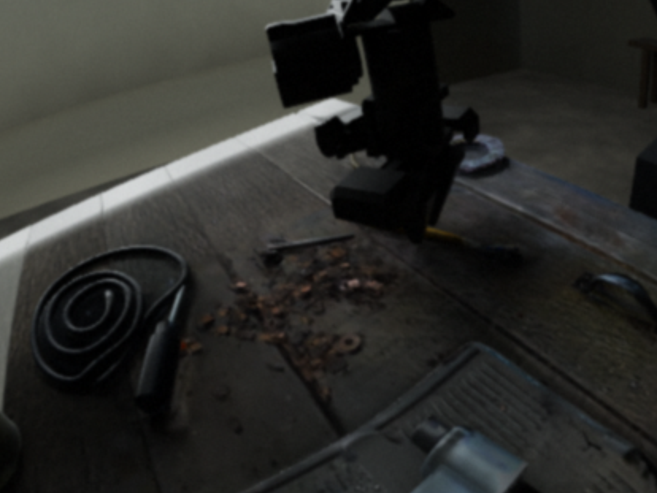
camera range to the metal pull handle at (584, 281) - 13.0 in
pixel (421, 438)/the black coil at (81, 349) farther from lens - The black coil at (81, 349)
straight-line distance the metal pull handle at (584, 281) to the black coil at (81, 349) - 17.6 in
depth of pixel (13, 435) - 11.1 in
